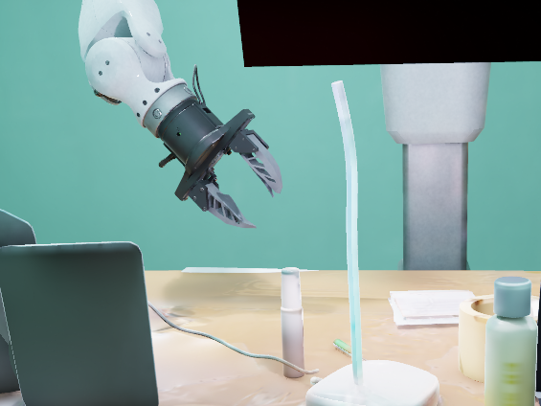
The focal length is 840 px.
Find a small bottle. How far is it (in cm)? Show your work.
Position in the image: (510, 403)
Edges: (484, 373), (536, 375)
Size in pixels = sqrt((536 - 484)^2 + (375 - 373)^2) = 52 px
True size ≈ 4.0 cm
Depth = focal length * true size / size in pixels = 840 * 4.0 / 52 = 64.6 cm
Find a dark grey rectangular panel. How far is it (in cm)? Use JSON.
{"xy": [60, 341], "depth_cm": 73.2}
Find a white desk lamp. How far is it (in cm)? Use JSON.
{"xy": [381, 404], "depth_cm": 69.5}
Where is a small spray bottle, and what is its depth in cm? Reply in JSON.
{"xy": [290, 336], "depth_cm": 81.1}
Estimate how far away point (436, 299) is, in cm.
104.2
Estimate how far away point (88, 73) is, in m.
1.06
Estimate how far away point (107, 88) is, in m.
1.05
